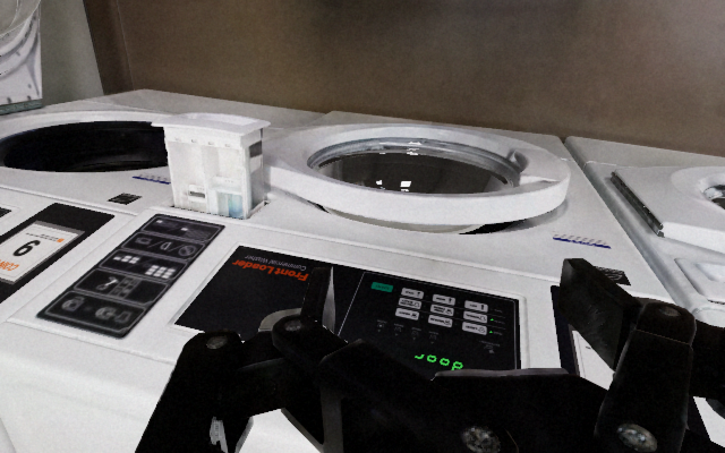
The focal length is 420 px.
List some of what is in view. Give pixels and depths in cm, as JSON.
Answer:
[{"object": "open washing machine drawer", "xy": [229, 157], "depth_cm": 61.8}]

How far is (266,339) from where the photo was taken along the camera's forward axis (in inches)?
4.50

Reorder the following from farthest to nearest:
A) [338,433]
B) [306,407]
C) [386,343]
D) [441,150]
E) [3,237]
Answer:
[441,150] > [3,237] > [386,343] > [306,407] > [338,433]

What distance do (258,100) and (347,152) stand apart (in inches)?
26.35

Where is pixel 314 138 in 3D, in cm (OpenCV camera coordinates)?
(-10.0, -18.2, 86.2)

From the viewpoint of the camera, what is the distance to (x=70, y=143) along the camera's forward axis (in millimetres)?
1084

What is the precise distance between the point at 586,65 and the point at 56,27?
5.065ft

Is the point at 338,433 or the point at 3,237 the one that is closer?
the point at 338,433

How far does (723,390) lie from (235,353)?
12.4 cm

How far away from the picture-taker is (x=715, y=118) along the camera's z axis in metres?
1.12

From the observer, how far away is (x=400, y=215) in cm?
57.9

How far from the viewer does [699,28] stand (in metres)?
1.05

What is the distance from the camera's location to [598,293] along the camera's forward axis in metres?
0.13

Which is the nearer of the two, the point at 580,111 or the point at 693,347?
the point at 693,347

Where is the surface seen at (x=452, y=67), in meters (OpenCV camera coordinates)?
(0.268, -0.473, 1.236)

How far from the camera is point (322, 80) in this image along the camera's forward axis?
1353mm

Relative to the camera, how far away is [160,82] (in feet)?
4.94

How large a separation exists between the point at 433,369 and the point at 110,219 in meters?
0.49
